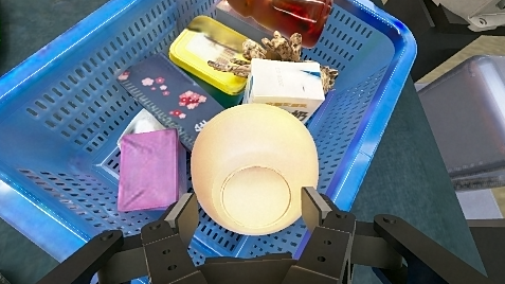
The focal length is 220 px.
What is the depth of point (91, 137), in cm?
23.1
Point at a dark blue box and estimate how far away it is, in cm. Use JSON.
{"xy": [175, 95], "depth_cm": 22.7}
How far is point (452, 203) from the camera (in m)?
0.306
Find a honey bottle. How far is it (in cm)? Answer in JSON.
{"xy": [301, 5], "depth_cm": 21.9}
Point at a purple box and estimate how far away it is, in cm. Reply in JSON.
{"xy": [149, 171], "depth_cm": 19.2}
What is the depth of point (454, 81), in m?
0.427
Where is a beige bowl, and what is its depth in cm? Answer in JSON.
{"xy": [241, 165], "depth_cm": 15.2}
